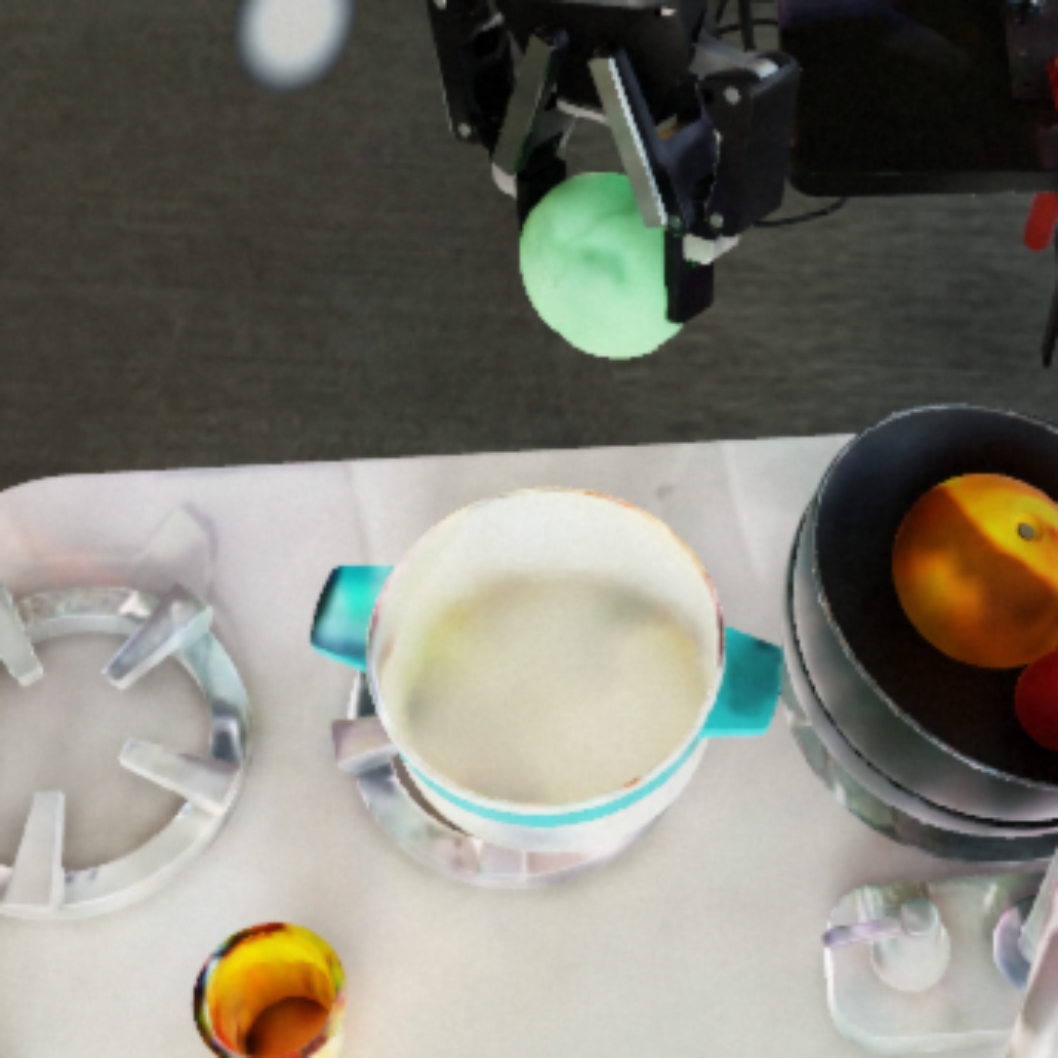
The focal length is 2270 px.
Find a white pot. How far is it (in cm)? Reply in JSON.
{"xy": [512, 619], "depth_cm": 87.2}
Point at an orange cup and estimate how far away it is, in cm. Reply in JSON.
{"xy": [299, 979], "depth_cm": 81.2}
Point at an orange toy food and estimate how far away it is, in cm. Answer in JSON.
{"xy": [961, 582], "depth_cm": 84.7}
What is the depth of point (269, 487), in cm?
92.7
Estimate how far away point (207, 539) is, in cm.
91.4
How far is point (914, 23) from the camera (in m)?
1.494
